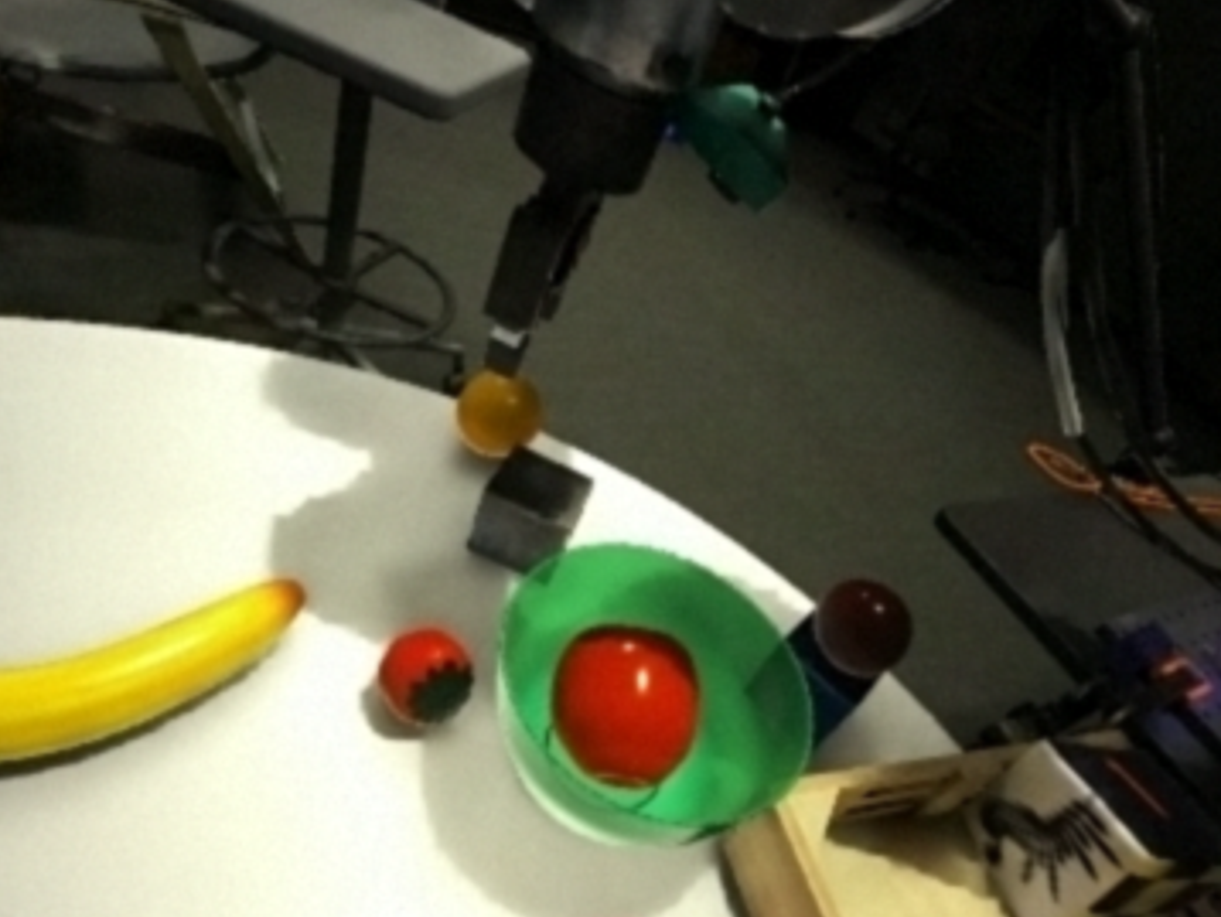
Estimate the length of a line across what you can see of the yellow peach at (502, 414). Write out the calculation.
Actual size ≈ 5.9 cm
Endpoints: (453, 414), (541, 414)
Size in the image = 541 - 453 = 88 px
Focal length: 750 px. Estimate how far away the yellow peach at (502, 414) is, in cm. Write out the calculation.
Depth = focal length · actual size / size in the image = 750 · 5.9 / 88 = 50.3 cm
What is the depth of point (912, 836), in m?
0.424
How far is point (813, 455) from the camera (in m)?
2.240
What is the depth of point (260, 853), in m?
0.308
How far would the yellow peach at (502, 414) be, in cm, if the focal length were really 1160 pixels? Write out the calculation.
Depth = focal length · actual size / size in the image = 1160 · 5.9 / 88 = 77.8 cm
